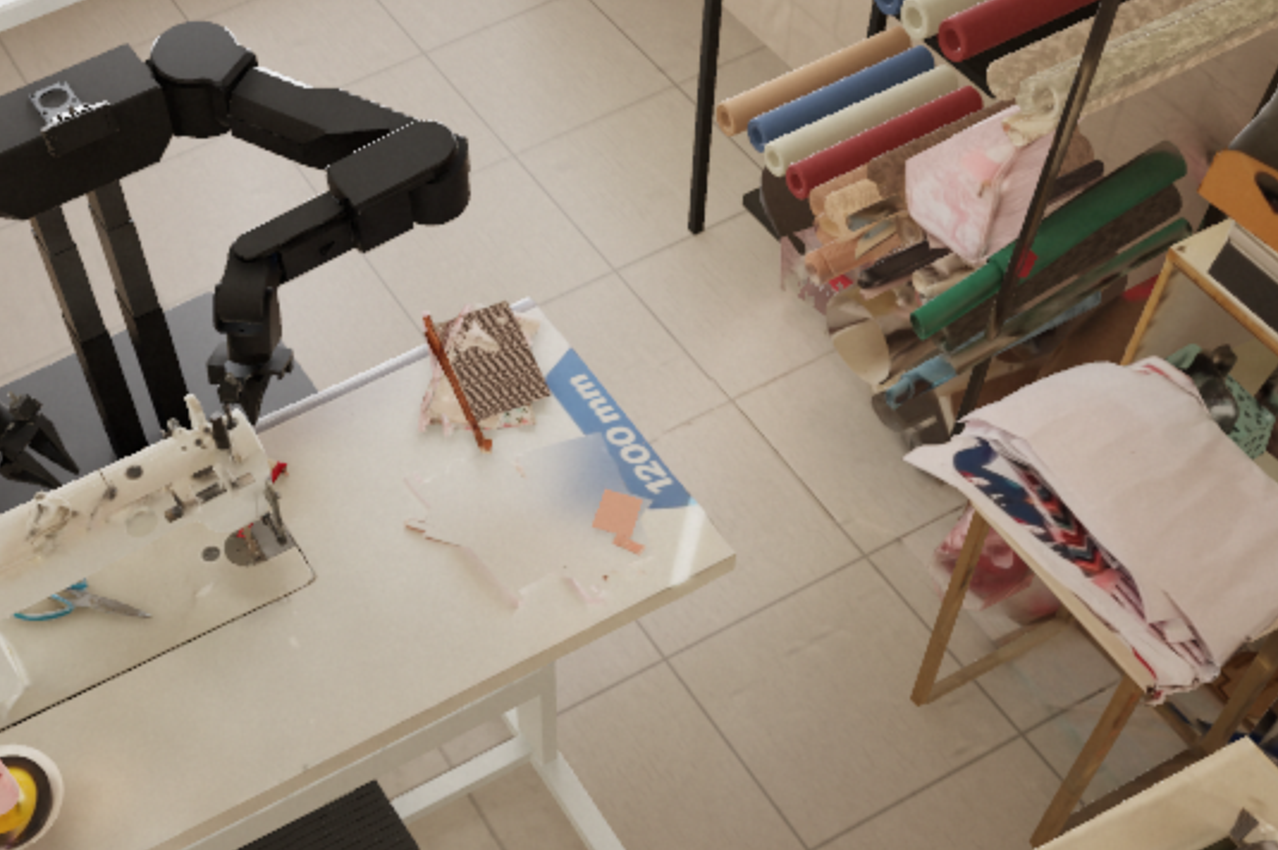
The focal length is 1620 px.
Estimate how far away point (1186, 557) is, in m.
2.12
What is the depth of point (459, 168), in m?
2.08
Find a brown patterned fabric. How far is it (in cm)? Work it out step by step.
Pixel: (495, 376)
Endpoints: (451, 387), (530, 350)
Apparent size = sqrt((530 - 451)^2 + (387 - 350)^2) = 87 px
Real size: about 12.4 cm
Depth = focal length * real size / apparent size = 1620 * 12.4 / 87 = 230.9 cm
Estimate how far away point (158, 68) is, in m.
2.17
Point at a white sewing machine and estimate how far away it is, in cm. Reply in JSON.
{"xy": [120, 528], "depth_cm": 189.2}
